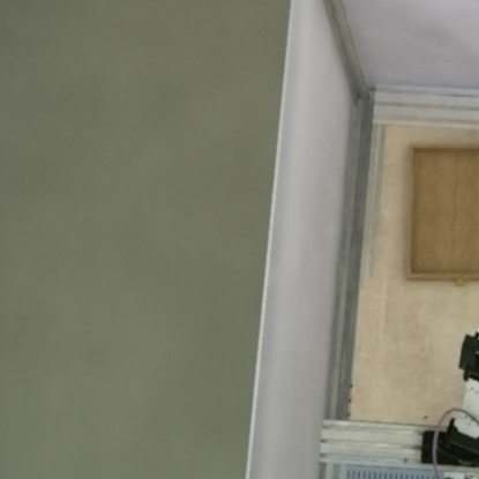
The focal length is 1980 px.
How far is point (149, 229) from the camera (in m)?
5.07
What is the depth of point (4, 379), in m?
5.00
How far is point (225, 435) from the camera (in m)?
4.93
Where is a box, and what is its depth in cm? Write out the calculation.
Position in the image: (463, 240)
Opposite edges: (458, 286), (462, 144)
Size in pixels = sqrt((462 - 458)^2 + (286 - 144)^2) = 142 px
True size: about 30.9 cm
Distance from the camera = focal length * true size / size in pixels = 1980 * 30.9 / 142 = 430.9 cm
